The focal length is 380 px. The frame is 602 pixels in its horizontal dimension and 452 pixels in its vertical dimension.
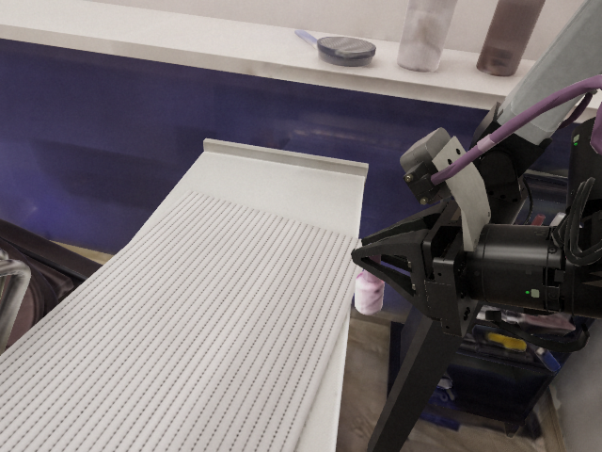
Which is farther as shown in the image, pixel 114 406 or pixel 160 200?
pixel 160 200

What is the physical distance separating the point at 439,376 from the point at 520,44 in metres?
0.579

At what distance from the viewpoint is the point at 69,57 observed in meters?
1.035

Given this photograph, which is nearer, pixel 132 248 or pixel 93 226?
pixel 132 248

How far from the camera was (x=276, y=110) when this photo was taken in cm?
99.1

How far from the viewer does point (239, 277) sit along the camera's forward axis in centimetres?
46.5

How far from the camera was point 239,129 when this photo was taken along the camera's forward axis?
3.438 feet

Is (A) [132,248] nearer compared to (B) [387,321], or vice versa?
(A) [132,248]

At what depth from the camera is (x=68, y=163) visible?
1.268m

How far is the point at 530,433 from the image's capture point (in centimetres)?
110.1

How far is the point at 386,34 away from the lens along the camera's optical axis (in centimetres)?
80.3

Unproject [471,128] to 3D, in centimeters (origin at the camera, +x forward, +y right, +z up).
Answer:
(90.6, 40.2, 22.9)

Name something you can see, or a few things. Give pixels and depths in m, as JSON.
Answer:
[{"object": "brown bottle", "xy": [514, 28], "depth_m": 0.617}, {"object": "nail polish bottle", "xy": [363, 293], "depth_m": 0.354}]

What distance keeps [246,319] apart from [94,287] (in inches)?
7.09

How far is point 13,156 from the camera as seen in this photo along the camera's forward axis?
1307 mm

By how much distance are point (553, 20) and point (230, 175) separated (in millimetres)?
669

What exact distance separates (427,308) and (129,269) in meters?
0.346

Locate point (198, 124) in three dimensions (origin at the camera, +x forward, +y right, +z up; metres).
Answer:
(1.069, -0.286, 0.281)
